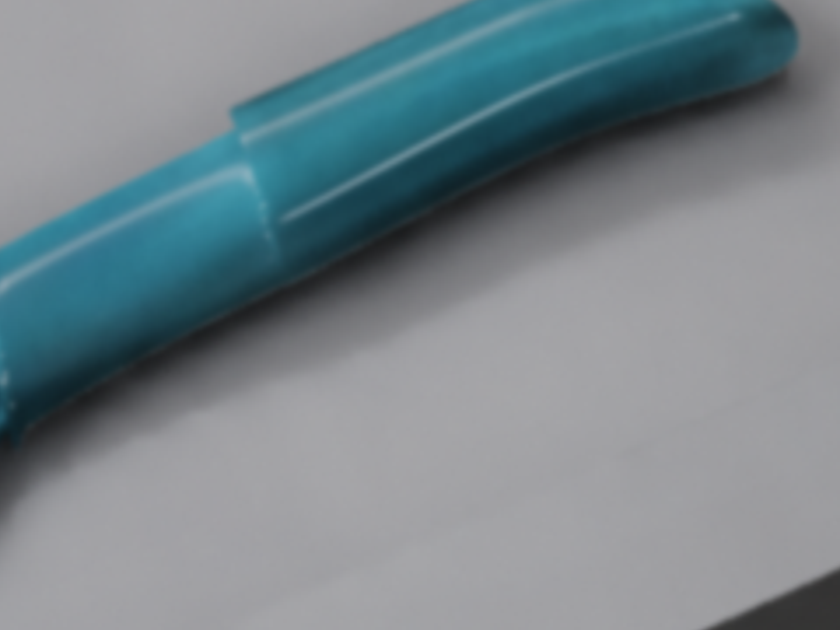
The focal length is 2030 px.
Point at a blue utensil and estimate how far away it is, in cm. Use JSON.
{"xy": [201, 253], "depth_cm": 21.0}
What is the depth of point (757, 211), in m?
0.21
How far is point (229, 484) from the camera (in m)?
0.20
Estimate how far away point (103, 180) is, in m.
0.23
